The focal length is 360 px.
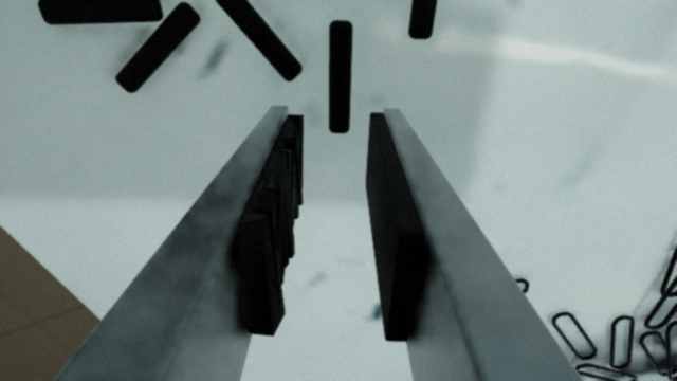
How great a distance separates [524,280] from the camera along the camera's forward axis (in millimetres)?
117

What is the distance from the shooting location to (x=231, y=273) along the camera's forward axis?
0.133 ft

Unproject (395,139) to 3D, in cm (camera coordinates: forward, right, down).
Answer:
(6.6, 1.0, -0.9)

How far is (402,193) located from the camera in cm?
4.9

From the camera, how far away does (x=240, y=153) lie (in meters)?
0.058

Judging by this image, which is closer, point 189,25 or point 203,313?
point 203,313

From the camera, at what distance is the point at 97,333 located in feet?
0.091

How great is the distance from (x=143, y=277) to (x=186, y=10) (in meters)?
0.067

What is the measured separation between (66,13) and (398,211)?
0.085 metres

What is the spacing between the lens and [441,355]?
0.034 metres

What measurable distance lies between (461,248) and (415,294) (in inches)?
0.44

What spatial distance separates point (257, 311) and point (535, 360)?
0.110ft

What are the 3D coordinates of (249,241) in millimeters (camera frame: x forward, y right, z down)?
(43, -11, 6)

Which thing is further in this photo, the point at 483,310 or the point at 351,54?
the point at 351,54

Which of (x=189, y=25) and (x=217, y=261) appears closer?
(x=217, y=261)

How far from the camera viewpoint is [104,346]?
0.027 meters

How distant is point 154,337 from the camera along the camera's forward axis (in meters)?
0.028
